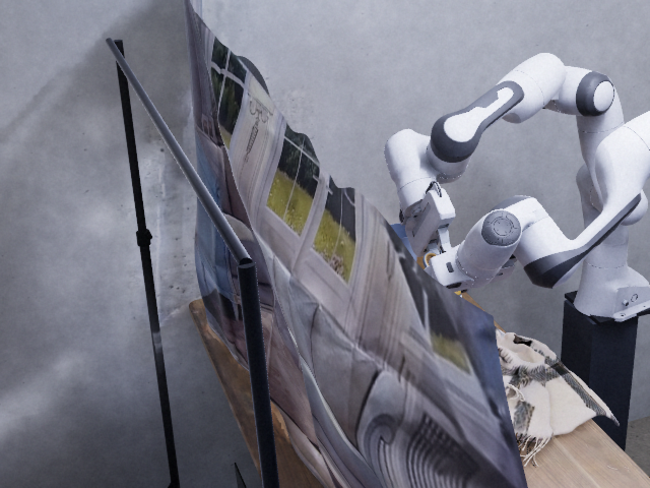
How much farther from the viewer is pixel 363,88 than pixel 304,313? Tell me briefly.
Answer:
by 1.15m
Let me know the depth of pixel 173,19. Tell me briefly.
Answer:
Looks like 2.41m.
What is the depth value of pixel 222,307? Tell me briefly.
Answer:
2.35m.
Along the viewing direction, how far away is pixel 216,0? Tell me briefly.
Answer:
About 2.43m from the camera.
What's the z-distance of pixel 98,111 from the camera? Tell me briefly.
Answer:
Roughly 2.44m.
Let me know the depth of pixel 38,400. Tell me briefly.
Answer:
Close to 2.70m.
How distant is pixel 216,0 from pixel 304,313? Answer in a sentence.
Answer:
I get 1.21m.
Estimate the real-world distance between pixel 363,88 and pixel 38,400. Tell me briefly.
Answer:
1.27m
